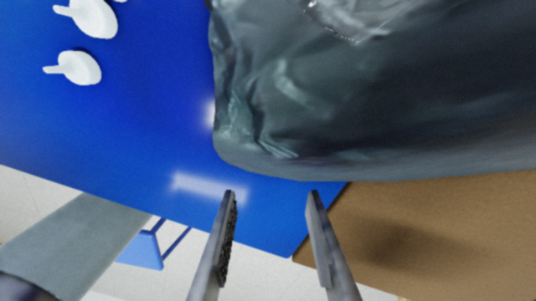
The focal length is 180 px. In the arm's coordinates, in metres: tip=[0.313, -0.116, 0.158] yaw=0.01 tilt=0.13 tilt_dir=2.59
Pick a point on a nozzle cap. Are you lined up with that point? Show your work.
Nozzle cap: pixel (79, 65)
Going straight down, the gripper lands at: (276, 158)
Gap right in the picture ≈ -0.205 m
Gap up in the picture ≈ 0.089 m
Picture right, in the arm's axes = (cos(yaw), sin(yaw)) = (cos(0.01), sin(0.01)) = (1.000, 0.010)
Picture up, in the arm's axes = (-sin(yaw), cos(yaw)) = (-0.010, 1.000)
Move = gap right × picture right + gap up × picture up = -0.205 × (1.000, 0.010) + 0.089 × (-0.010, 1.000) = (-0.206, 0.087) m
Target = tip + move = (0.313, -0.116) + (-0.206, 0.087) = (0.107, -0.029) m
Distance to move = √((-0.206)² + 0.087²) = 0.224 m
Lined up (within 0.02 m)? 0.224 ≥ 0.02, so no
